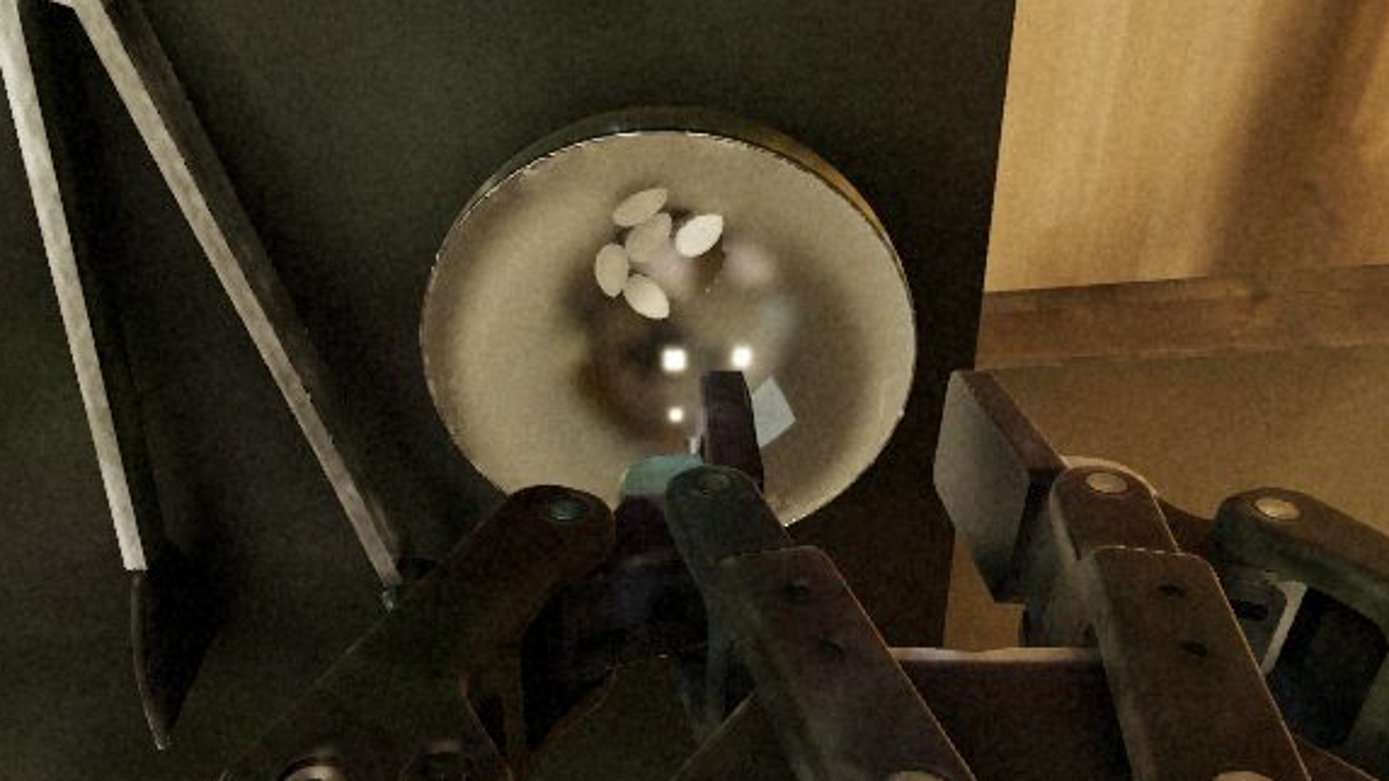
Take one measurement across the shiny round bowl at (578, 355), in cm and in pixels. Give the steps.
Actual size ≈ 12.4 cm
Edge pixels: (426, 289), (915, 331)
Size in pixels = √((915 - 426)² + (331 - 289)²) = 491 px
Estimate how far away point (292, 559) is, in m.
0.387
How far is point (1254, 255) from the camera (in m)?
1.041
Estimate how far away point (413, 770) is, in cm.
8.1
